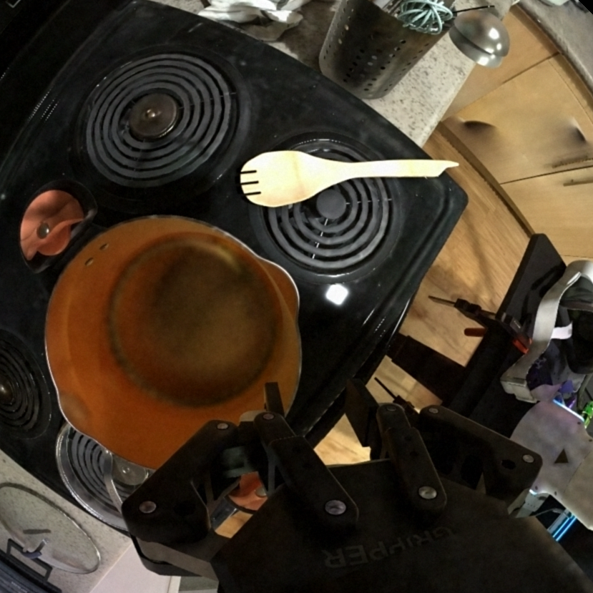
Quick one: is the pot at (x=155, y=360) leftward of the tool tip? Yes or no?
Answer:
Yes
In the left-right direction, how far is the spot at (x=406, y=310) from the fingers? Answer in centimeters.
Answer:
Right by 19.5 centimeters
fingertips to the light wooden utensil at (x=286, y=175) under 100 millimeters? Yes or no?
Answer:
No
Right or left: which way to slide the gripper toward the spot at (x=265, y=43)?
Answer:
Left
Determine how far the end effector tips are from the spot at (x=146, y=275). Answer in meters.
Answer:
Approximately 0.259 meters
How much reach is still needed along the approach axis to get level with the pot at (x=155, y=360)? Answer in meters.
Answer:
Approximately 0.198 meters
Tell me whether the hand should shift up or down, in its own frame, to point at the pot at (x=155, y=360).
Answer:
Down
